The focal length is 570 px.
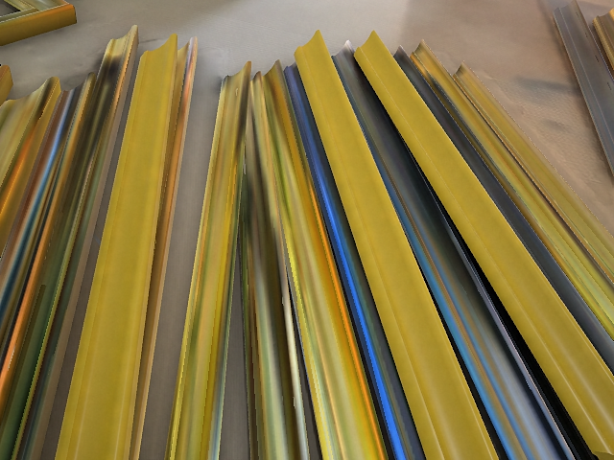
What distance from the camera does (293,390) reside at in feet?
0.68

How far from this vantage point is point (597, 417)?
0.689 feet

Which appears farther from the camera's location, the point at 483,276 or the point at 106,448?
the point at 483,276

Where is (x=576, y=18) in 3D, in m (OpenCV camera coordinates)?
(0.247, -0.194, 0.525)

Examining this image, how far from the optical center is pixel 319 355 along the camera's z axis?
0.23m

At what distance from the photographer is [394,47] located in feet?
1.49

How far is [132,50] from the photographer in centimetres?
37.1

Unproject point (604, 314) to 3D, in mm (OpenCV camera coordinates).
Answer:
(137, 39, 264)

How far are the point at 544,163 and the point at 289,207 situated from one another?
16.2 centimetres

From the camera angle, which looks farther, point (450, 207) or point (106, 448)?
point (450, 207)

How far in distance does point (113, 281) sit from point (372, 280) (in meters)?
0.10

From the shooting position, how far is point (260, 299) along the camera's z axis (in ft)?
0.80

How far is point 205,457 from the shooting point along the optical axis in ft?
0.62

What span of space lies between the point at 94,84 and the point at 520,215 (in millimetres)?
255

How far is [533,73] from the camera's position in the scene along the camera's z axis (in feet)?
1.50

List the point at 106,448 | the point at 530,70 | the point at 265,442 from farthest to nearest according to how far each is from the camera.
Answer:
the point at 530,70, the point at 265,442, the point at 106,448

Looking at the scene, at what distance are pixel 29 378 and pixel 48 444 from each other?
24mm
